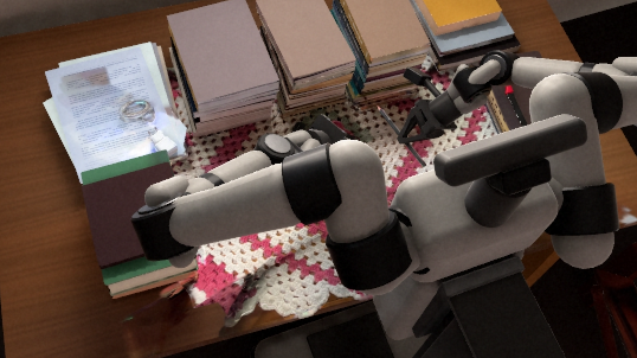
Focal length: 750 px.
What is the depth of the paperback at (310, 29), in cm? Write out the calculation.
Physical size ~ 14.2 cm
Endpoints: (275, 47), (333, 19)
Apparent size = sqrt((333 - 275)**2 + (47 - 19)**2) = 64 px
Depth = focal length * physical size / apparent size = 750 * 14.2 / 64 = 166.4 cm
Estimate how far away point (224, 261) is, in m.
1.48
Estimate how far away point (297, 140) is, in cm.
132.3
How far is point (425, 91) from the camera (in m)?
1.72
